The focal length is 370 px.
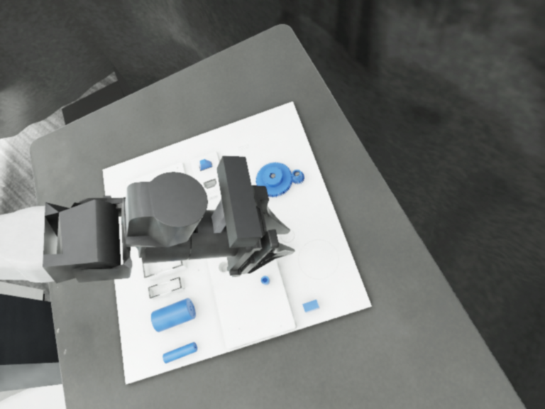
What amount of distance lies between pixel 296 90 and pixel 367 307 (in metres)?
0.409

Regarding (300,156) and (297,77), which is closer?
(300,156)

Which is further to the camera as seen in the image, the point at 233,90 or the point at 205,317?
the point at 233,90

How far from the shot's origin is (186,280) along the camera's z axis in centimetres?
59.5

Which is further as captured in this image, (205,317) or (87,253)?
(205,317)

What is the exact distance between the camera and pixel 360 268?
558 mm

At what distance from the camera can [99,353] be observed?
0.584m

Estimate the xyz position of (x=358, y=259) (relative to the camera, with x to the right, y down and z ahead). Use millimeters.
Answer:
(131, 84, 563)

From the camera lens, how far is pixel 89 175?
28.17 inches

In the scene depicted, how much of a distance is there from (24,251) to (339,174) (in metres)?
0.451

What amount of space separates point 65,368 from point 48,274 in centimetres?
32.3

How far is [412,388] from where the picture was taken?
19.27 inches

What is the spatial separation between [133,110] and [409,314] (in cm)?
63.3

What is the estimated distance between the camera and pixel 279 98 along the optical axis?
2.290 ft

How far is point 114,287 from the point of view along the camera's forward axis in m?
0.621

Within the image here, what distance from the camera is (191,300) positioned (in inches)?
22.90

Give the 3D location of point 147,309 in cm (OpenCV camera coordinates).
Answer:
(-19.8, 16.8, 58.9)
